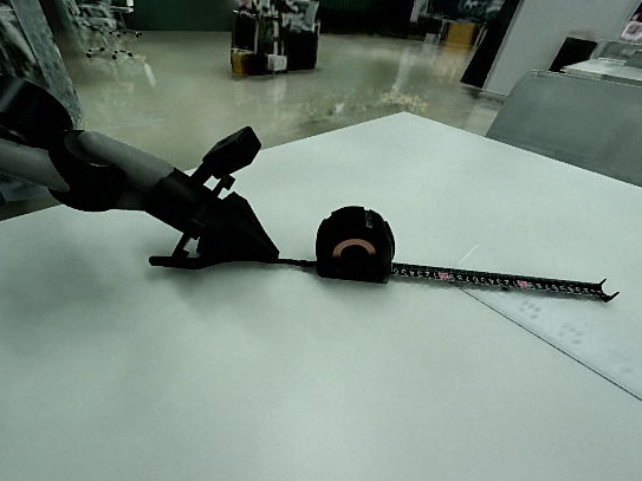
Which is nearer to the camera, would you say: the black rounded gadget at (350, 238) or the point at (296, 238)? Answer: The black rounded gadget at (350, 238)
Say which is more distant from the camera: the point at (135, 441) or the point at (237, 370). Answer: The point at (237, 370)
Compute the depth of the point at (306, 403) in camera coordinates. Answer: 229 millimeters
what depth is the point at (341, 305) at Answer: 315 millimeters
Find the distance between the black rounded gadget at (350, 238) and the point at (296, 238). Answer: 116 millimeters
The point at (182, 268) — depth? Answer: 331 millimeters
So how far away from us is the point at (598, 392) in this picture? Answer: 269 millimeters
